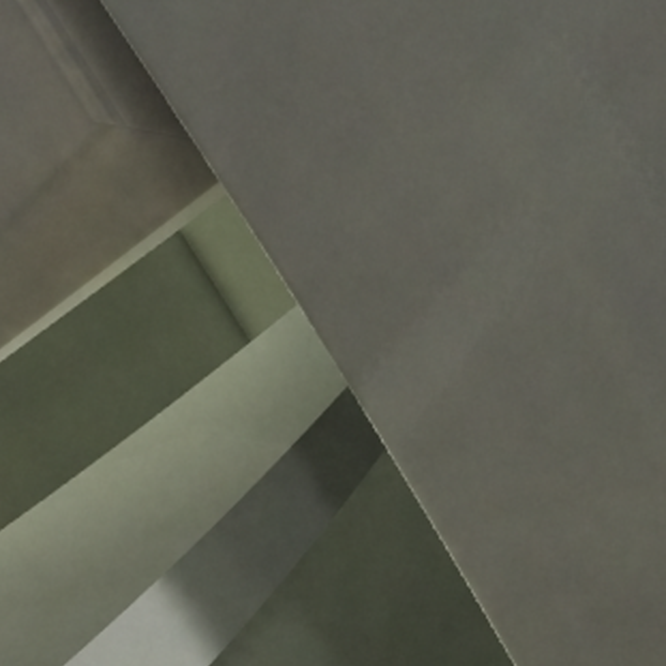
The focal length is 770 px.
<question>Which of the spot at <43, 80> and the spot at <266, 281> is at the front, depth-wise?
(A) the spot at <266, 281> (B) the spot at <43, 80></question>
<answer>B</answer>
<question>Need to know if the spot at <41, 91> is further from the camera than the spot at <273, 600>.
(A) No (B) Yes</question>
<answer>A</answer>
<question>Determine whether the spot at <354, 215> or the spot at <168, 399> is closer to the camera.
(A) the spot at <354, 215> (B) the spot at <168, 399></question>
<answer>A</answer>
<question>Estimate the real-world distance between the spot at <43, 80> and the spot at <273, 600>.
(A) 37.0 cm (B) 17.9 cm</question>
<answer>B</answer>
